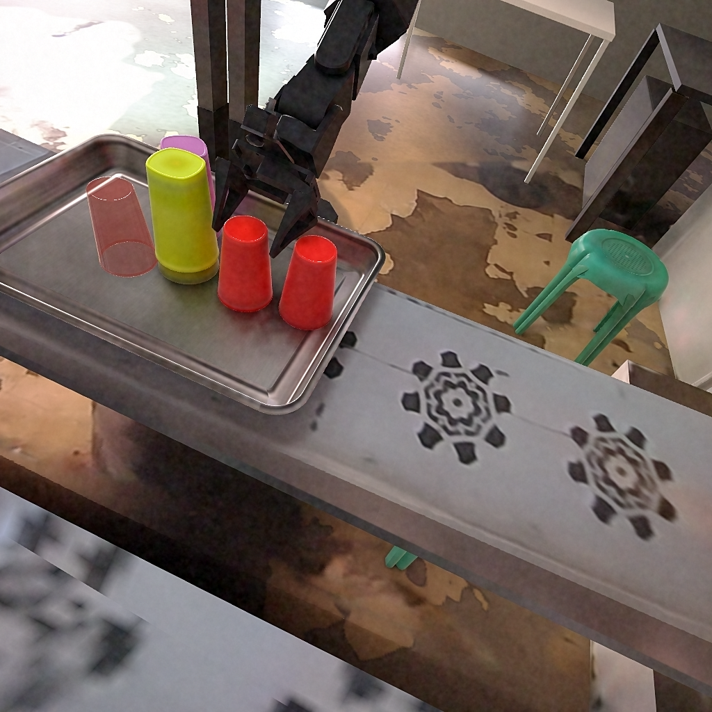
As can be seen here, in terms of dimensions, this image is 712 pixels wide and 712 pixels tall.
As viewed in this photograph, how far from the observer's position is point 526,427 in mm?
557

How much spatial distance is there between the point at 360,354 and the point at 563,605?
0.353 m

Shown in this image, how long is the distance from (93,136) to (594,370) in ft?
2.764

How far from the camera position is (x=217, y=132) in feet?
4.011

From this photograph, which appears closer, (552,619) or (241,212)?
(552,619)

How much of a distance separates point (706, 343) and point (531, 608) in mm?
1826

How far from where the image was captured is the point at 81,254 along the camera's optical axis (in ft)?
1.873

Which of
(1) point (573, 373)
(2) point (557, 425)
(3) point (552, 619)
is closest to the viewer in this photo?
(3) point (552, 619)

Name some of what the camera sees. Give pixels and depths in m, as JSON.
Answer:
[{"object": "translucent red cup", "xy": [113, 212], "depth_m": 0.498}, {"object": "yellow cup", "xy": [176, 191], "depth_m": 0.477}, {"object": "green plastic stool", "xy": [635, 279], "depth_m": 1.435}]

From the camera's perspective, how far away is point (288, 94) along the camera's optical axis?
501 mm

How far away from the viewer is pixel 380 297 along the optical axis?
0.645 meters

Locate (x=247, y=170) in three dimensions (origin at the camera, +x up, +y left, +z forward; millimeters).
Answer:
(233, 137, 541)

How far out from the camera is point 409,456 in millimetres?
497

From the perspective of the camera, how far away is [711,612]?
1.514 ft

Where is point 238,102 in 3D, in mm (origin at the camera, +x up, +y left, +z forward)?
(661, 306, 1121)

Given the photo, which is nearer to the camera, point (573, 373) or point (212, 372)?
point (212, 372)

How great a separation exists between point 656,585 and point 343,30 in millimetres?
740

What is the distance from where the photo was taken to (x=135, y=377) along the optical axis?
0.485 metres
